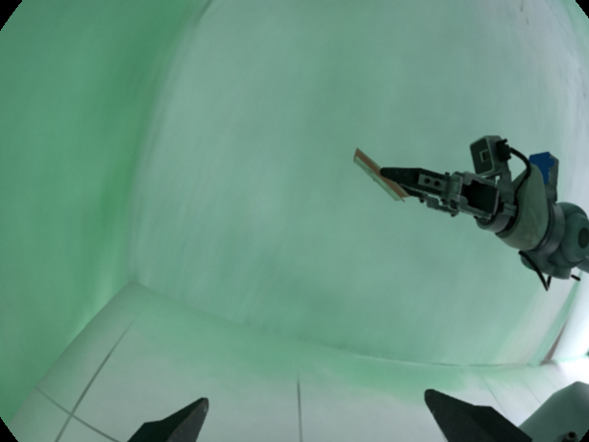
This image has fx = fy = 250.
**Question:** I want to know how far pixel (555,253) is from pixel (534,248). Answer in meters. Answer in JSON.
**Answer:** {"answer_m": 0.047}

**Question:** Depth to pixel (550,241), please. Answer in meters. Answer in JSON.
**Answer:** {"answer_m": 0.173}

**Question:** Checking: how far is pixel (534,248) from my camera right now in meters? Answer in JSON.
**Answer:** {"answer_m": 0.192}

